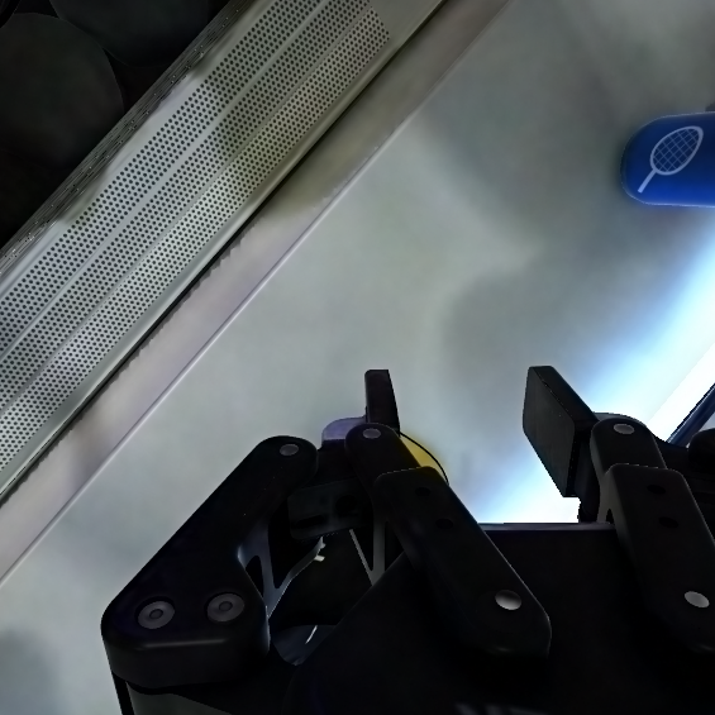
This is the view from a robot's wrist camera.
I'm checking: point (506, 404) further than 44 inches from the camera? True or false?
false

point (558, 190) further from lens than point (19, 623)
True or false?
true

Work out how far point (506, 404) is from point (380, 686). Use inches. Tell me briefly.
Around 18.6 inches, point to point.

